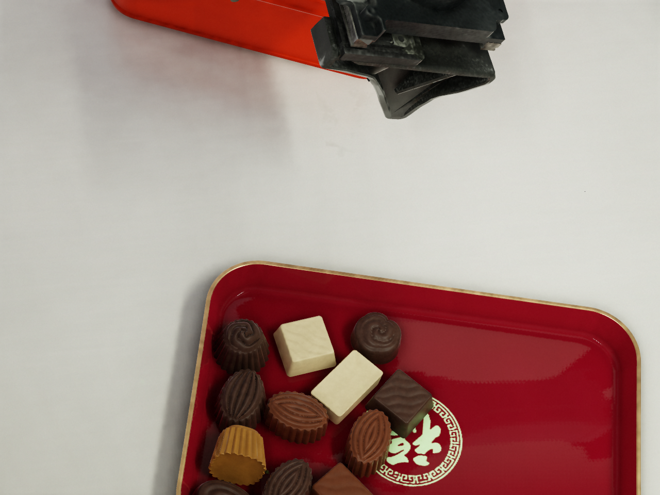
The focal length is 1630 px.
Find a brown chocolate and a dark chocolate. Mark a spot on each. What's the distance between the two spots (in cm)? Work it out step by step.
Brown chocolate: at (304, 426), depth ≈ 85.5 cm
Dark chocolate: at (375, 334), depth ≈ 88.9 cm
Difference across the image ≈ 6.0 cm
Depth difference = 88.9 - 85.5 = 3.4 cm
Total distance = √(difference across the image² + depth difference²) = √(6.0² + 3.4²) = 6.9 cm
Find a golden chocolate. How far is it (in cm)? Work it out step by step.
Pixel: (249, 461)
Edge pixels: (215, 447), (265, 464)
Size in the image = √((265 - 215)² + (464 - 447)²) = 53 px
True size ≈ 2.8 cm
Depth = focal length · true size / size in the image = 1630 · 2.8 / 53 = 86.1 cm
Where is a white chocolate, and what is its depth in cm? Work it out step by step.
Pixel: (299, 348)
Edge pixels: (298, 320), (310, 372)
Size in the image = √((310 - 298)² + (372 - 320)²) = 53 px
True size ≈ 2.9 cm
Depth = focal length · true size / size in the image = 1630 · 2.9 / 53 = 89.2 cm
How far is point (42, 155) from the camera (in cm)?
94.7
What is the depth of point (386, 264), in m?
0.935
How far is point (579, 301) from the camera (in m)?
0.937
